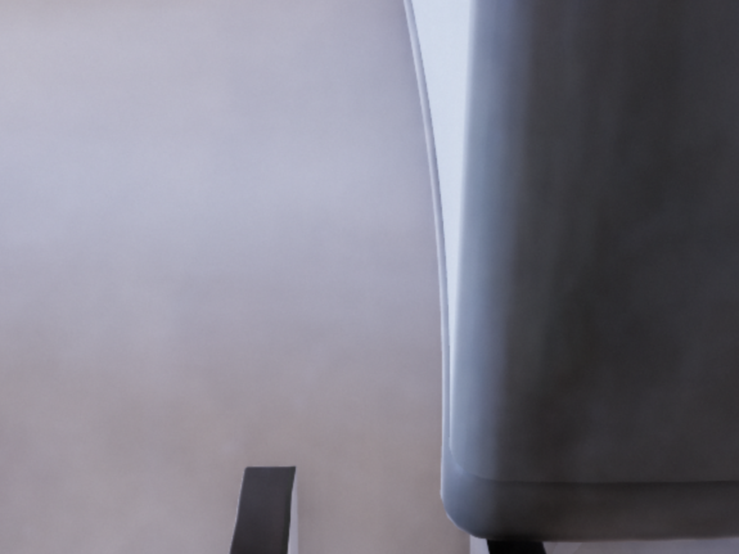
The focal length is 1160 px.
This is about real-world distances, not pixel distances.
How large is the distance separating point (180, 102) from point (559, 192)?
0.204 meters

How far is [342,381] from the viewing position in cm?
22.8

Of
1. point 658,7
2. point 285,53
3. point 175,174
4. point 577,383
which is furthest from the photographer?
point 285,53

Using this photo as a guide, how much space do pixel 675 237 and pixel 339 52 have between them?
21.8cm

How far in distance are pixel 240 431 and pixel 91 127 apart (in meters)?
0.110

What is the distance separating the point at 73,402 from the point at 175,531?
3.8cm

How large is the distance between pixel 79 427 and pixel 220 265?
0.172 ft

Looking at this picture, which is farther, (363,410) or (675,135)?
(363,410)

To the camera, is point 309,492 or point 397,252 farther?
point 397,252

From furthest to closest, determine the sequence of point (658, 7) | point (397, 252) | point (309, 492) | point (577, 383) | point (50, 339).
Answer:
point (397, 252)
point (50, 339)
point (309, 492)
point (577, 383)
point (658, 7)

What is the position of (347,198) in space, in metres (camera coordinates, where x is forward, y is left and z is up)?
(0.272, 0.005, 0.018)

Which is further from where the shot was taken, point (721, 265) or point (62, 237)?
point (62, 237)

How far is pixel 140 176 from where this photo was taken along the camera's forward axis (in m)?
0.277

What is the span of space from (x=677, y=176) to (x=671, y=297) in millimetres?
14

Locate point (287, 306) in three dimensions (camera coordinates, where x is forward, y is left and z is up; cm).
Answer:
(24.4, 1.7, -0.6)

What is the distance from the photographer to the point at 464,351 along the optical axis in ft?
0.414

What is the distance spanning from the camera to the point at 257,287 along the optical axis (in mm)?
248

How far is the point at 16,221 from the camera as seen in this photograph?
0.263 m

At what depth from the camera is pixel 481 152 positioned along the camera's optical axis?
11.4 cm

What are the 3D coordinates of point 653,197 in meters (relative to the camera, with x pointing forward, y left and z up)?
(0.114, -0.028, 0.008)

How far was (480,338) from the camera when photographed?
12.3 centimetres

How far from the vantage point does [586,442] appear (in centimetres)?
12.9

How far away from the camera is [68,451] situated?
8.38 inches
